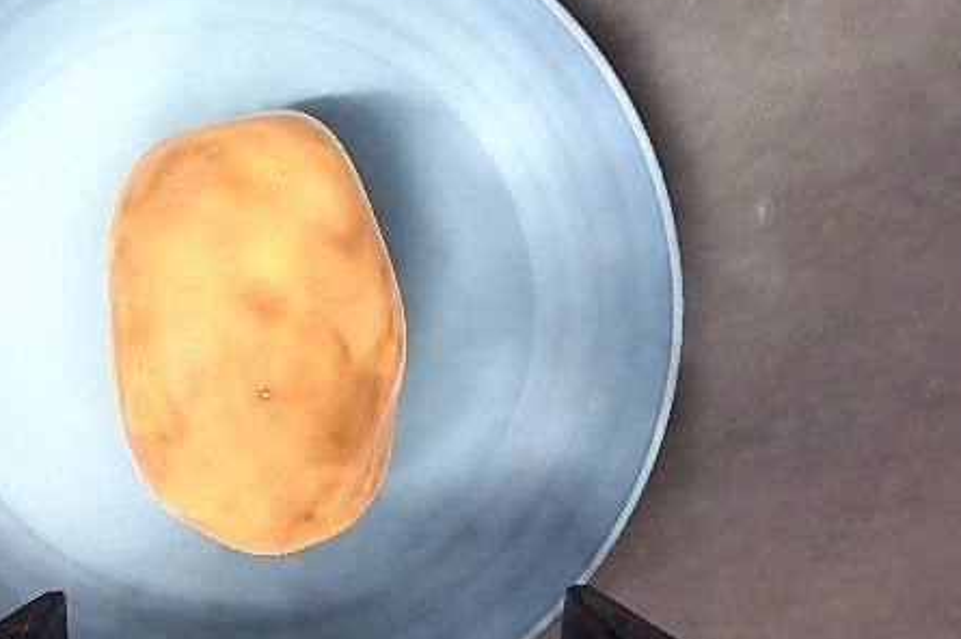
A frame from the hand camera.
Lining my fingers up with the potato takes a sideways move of 0.3 inches left.
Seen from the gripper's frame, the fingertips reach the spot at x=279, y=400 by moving 0.2 inches left, 0.5 inches up and 2.1 inches forward.
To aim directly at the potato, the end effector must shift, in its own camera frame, up.
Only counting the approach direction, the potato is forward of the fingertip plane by 2.1 inches.
